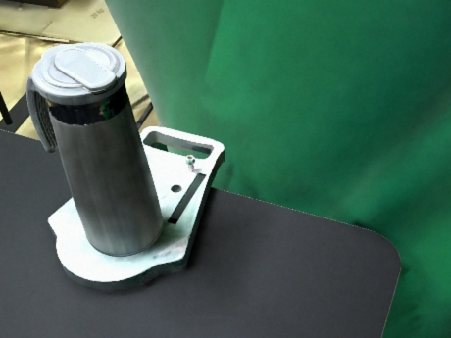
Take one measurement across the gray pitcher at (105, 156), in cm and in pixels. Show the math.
Real size ≈ 8.6 cm
Endpoints: (63, 169), (143, 146)
Apparent size = sqrt((143 - 63)^2 + (169 - 146)^2) = 83 px
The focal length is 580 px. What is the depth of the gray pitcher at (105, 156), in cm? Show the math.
Distance = focal length * real size / apparent size = 580 * 8.6 / 83 = 60.1 cm
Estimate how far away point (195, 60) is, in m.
0.878
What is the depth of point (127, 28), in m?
1.155
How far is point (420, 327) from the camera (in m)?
0.805
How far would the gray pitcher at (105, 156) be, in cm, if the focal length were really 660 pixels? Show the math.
Distance = focal length * real size / apparent size = 660 * 8.6 / 83 = 68.4 cm
